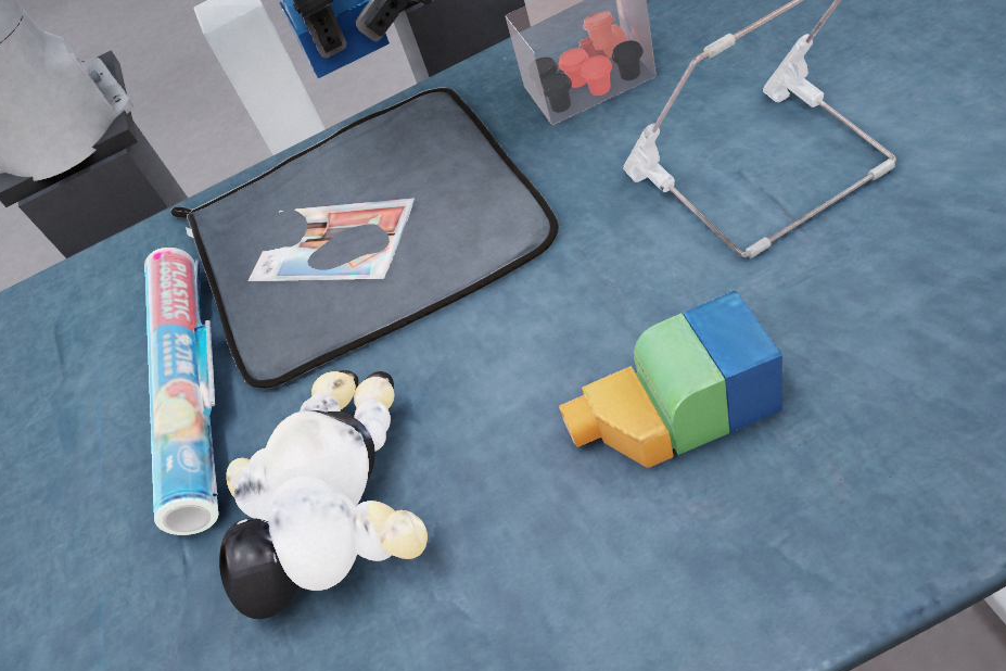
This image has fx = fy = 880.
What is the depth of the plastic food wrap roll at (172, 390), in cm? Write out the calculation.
Actual span: about 5.3 cm
Opposite edges: (150, 392), (213, 389)
Apparent span = sqrt((213 - 150)^2 + (392 - 389)^2) = 63 px
Depth = focal length * actual span / apparent span = 880 * 5.3 / 63 = 74.0 cm
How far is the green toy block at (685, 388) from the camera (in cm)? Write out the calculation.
Actual span: about 8.6 cm
Opposite edges: (654, 324), (711, 440)
Apparent span = sqrt((711 - 654)^2 + (440 - 324)^2) = 129 px
Depth = focal length * actual span / apparent span = 880 * 8.6 / 129 = 58.7 cm
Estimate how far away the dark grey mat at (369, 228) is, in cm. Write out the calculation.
Actual span: about 30.0 cm
Opposite edges: (215, 302), (512, 160)
Apparent span = sqrt((512 - 215)^2 + (302 - 160)^2) = 329 px
Depth = focal length * actual span / apparent span = 880 * 30.0 / 329 = 80.2 cm
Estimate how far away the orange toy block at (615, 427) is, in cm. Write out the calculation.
Actual span: about 6.2 cm
Opposite edges: (577, 447), (655, 408)
Apparent span = sqrt((655 - 577)^2 + (447 - 408)^2) = 87 px
Depth = focal length * actual span / apparent span = 880 * 6.2 / 87 = 62.7 cm
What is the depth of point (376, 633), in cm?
57.9
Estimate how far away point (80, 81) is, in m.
0.983
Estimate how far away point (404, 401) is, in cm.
68.4
